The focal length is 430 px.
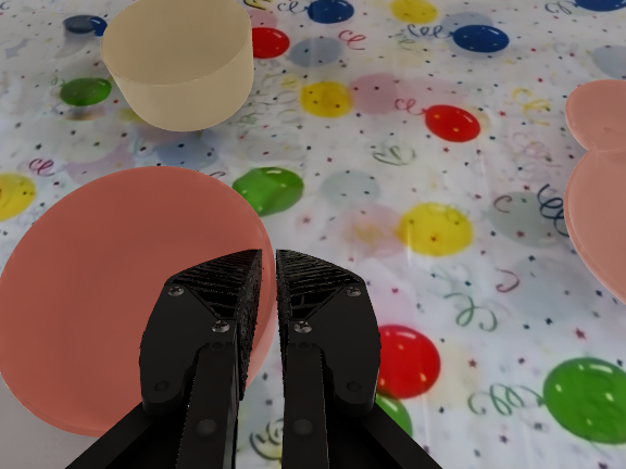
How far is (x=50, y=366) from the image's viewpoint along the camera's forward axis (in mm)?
172

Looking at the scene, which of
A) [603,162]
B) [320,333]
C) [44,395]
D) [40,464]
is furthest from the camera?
[603,162]

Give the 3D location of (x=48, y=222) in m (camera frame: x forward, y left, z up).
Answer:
(0.172, 0.112, 0.005)

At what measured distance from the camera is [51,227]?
17.5 centimetres

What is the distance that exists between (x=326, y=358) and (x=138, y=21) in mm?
327

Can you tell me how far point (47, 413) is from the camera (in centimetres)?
13.7

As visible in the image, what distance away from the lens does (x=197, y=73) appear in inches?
13.79

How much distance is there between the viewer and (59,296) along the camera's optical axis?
0.190m

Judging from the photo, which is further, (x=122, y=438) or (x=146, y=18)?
(x=146, y=18)

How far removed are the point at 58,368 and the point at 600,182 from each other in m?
0.327

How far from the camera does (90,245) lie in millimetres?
200

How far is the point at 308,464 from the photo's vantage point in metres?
0.073

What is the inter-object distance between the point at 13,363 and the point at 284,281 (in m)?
0.107

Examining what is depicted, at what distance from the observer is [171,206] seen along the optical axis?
206 millimetres

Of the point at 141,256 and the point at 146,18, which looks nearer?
the point at 141,256

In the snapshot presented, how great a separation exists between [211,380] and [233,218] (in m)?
0.115

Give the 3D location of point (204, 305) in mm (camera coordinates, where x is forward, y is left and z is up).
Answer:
(120, 31, -20)
